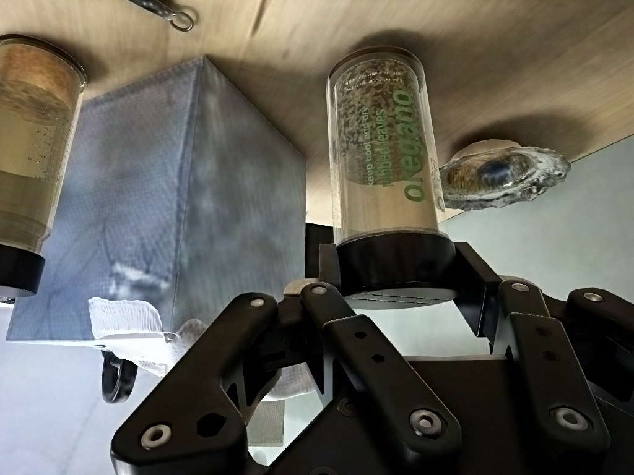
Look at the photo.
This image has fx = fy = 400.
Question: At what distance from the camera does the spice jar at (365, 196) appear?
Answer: 150 millimeters

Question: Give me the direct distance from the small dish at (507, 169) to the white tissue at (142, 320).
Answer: 251 millimeters

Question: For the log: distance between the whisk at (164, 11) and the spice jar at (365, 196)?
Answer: 111 millimeters

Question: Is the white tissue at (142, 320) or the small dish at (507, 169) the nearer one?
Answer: The white tissue

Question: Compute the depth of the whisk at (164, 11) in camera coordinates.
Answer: 161 millimeters

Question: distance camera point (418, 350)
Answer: 423 millimeters

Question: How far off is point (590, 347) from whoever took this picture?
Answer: 115 millimeters

